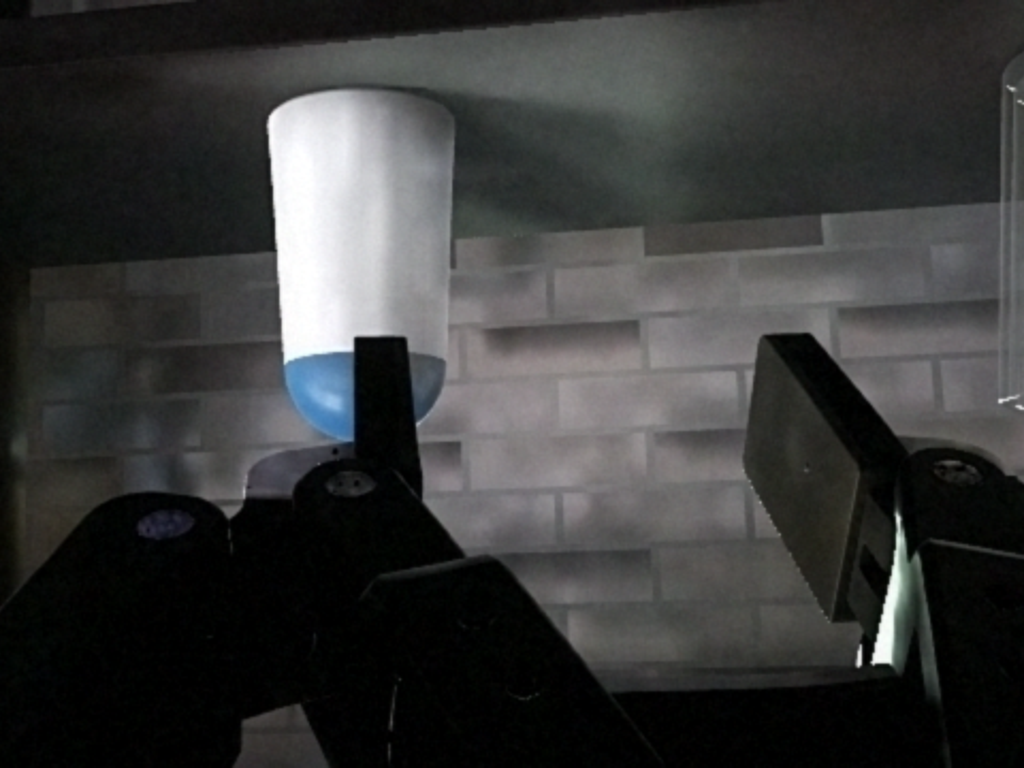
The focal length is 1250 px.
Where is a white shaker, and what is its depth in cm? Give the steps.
Position in the image: (385, 220)
Endpoints: (277, 264), (450, 264)
Apparent size = 450 − 277 = 173 px
True size ≈ 3.1 cm
Depth = focal length × true size / apparent size = 1250 × 3.1 / 173 = 22.4 cm
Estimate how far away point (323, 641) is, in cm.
12.3
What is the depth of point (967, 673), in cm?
9.2
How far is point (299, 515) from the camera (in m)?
0.119
